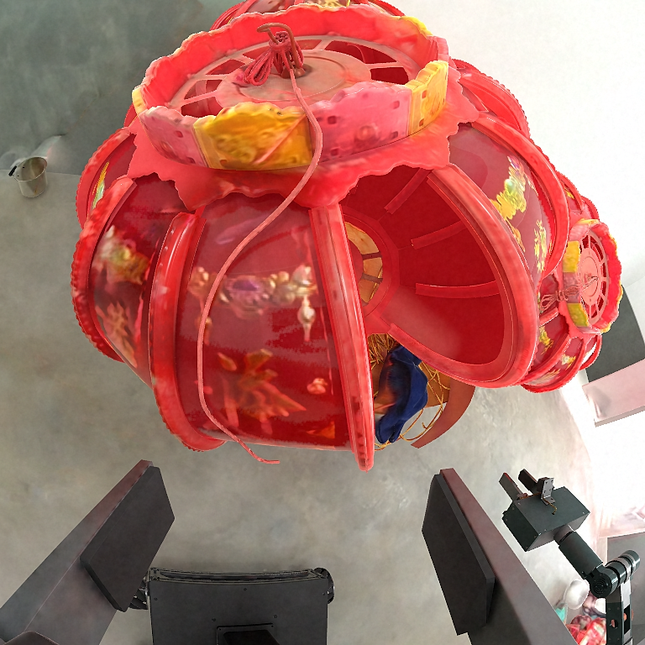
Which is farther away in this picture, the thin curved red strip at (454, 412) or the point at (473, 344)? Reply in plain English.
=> As for the thin curved red strip at (454, 412) and the point at (473, 344), the farther away is the thin curved red strip at (454, 412).
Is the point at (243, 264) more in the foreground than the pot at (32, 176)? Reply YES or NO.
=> YES
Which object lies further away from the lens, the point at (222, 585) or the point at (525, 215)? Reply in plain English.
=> Ranking the point at (222, 585) and the point at (525, 215) by depth, the farther comes out as the point at (222, 585).
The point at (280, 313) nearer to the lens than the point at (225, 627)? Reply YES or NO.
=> YES
